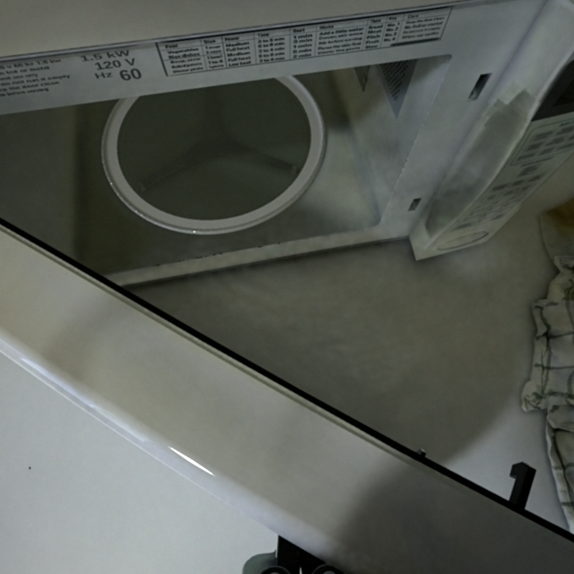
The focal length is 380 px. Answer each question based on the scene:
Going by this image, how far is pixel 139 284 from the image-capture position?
1.498 feet

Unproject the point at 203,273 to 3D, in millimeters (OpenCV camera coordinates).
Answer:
(-106, -17, 480)

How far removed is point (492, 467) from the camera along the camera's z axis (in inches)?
15.64

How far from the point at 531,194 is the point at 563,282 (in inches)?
5.29

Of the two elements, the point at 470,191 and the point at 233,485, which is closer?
the point at 233,485

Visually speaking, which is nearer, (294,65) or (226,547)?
(294,65)

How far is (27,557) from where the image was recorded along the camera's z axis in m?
0.369

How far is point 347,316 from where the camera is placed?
458 millimetres

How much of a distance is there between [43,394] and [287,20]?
442mm

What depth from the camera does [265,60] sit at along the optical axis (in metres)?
0.223

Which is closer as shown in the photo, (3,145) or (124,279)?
(3,145)

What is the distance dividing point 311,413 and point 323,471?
1.8cm

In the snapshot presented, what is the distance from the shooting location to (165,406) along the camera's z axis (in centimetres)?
12.8

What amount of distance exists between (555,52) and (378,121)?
188mm

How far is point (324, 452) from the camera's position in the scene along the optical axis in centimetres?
12.4

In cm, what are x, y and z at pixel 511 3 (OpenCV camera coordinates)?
(13.1, -16.5, 21.8)

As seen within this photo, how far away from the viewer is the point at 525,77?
249 mm

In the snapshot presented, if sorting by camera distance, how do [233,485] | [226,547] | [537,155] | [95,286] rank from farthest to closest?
[226,547] → [537,155] → [95,286] → [233,485]

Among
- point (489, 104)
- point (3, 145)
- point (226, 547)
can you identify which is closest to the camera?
point (489, 104)

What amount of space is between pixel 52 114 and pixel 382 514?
510 mm

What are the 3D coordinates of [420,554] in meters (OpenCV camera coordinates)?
(0.040, 0.081, 0.112)

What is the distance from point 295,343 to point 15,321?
33.2cm

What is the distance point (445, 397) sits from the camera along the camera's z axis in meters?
0.424
